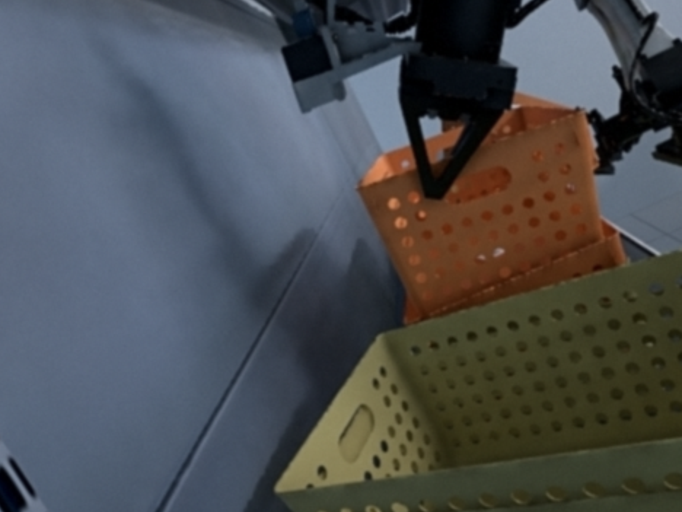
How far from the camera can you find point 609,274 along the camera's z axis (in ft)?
1.219

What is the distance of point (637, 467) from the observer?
0.765 feet

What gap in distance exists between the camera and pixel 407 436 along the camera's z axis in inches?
17.43

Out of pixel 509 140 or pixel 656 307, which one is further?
pixel 509 140

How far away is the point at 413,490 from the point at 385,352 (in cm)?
17.7

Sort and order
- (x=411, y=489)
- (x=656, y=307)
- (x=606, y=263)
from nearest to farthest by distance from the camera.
1. (x=411, y=489)
2. (x=656, y=307)
3. (x=606, y=263)

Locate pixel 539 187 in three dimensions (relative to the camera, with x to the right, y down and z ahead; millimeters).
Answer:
(141, -50, 418)

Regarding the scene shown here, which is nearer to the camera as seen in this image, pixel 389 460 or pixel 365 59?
pixel 365 59

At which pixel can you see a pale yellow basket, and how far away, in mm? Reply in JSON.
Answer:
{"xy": [538, 474], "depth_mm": 253}

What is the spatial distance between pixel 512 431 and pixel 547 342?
76 mm

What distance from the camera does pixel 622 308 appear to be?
37.4 centimetres

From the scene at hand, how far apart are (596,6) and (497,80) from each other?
2.864 feet

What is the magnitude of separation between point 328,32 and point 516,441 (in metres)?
0.310

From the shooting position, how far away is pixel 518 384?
0.423 metres

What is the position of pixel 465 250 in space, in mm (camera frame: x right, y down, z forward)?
(93, -6, 440)

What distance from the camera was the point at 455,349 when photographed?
0.436 m

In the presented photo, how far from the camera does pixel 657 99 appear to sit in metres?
0.890

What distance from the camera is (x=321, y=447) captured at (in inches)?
14.46
